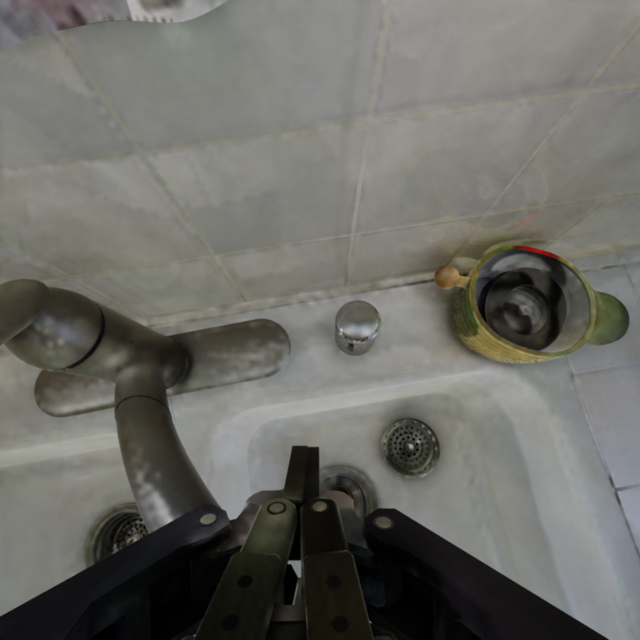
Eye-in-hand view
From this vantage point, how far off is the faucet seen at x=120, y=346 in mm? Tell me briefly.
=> 237 mm or so.
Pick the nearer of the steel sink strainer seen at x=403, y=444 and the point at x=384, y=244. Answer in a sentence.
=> The point at x=384, y=244 is the nearer one.
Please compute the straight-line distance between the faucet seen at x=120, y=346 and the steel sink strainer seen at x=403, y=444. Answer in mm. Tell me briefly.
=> Looks like 419 mm.
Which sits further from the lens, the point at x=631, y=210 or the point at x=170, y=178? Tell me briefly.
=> The point at x=631, y=210, I'd say.
